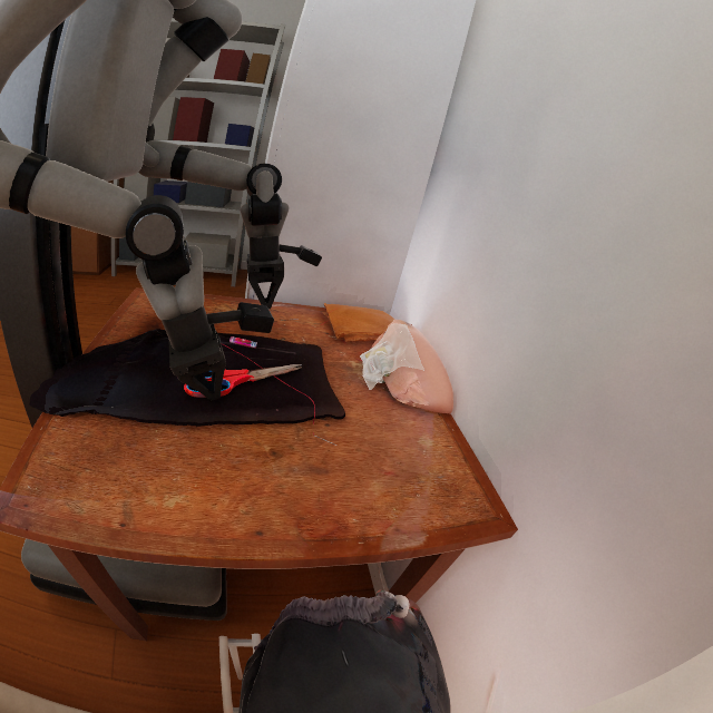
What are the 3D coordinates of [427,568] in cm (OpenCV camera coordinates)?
(11.0, 33.0, 49.0)

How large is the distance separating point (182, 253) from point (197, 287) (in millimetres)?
46

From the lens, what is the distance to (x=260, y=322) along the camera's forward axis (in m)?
0.44

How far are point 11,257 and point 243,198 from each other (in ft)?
6.38

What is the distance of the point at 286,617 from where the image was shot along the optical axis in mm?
293

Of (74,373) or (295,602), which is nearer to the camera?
(295,602)

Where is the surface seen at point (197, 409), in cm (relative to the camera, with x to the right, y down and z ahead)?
(-22.1, 7.4, 46.7)

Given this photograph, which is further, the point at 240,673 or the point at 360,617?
the point at 240,673

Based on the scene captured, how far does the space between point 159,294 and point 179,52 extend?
439 millimetres

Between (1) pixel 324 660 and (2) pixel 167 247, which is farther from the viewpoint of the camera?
(2) pixel 167 247

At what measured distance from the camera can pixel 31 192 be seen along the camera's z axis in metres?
0.23

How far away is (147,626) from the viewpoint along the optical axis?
1.881ft

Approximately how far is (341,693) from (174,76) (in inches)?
34.32

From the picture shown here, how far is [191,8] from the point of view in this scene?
349mm

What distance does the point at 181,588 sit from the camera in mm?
548

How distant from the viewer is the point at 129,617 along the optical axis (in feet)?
1.57

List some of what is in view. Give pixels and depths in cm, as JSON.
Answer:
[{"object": "translucent plastic bag", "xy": [389, 353], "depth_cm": 62.4}, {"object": "pink pouch", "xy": [403, 379], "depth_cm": 61.1}, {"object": "folded mustard cloth", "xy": [364, 321], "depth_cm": 80.0}, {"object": "dark garment", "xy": [99, 387], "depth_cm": 44.8}]

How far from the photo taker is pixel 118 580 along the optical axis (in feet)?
1.67
